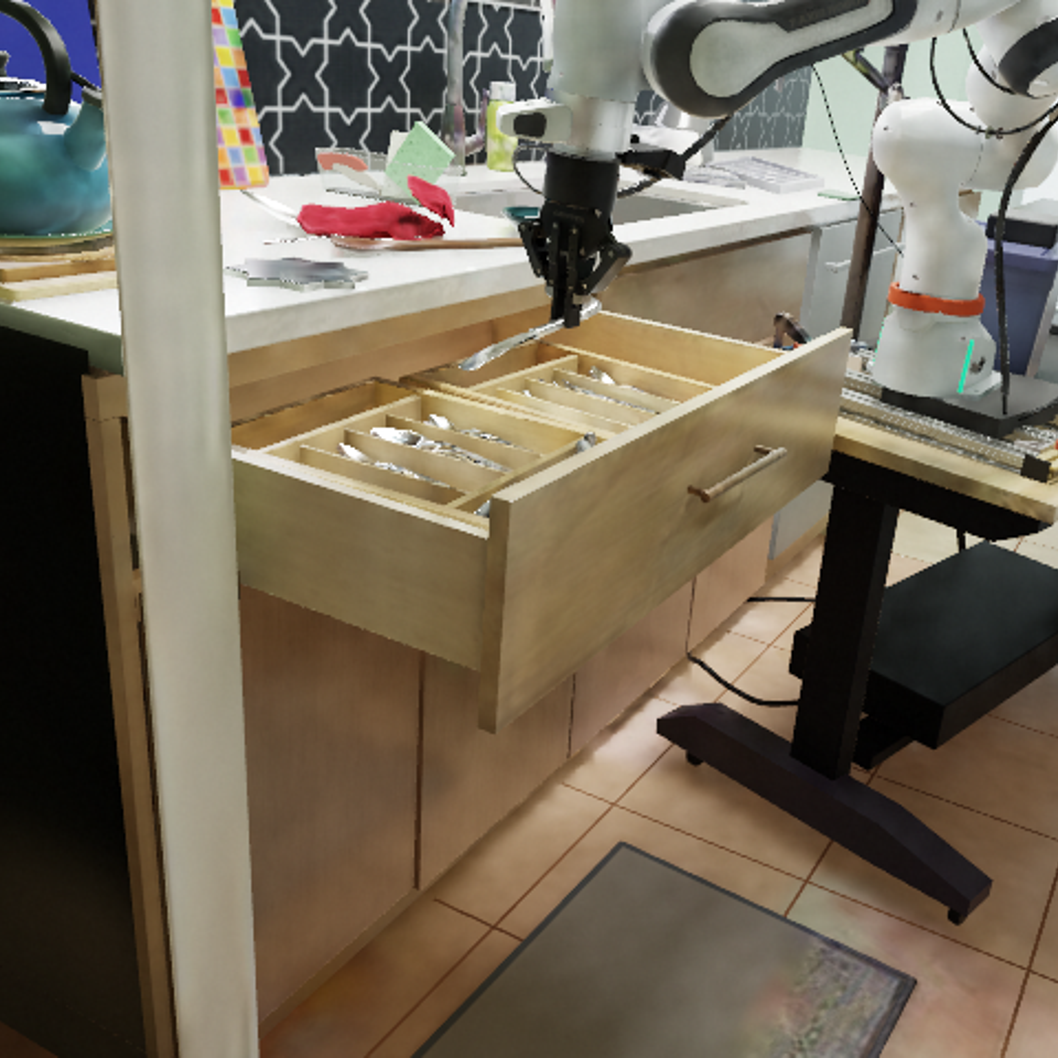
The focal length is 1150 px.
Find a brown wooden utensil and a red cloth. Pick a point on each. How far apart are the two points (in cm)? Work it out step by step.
Brown wooden utensil: at (384, 245), depth ~ 138.8 cm
Red cloth: at (411, 225), depth ~ 150.2 cm
Gap across the image ~ 5.4 cm
Depth gap = 150.2 - 138.8 = 11.4 cm
Straight-line distance = sqrt(gap across the image**2 + depth gap**2) = sqrt(5.4**2 + 11.4**2) = 12.6 cm
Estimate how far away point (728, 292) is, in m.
2.092
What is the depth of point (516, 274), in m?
1.444
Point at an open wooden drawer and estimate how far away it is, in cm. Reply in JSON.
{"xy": [547, 587], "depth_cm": 93.0}
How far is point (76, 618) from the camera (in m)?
1.092
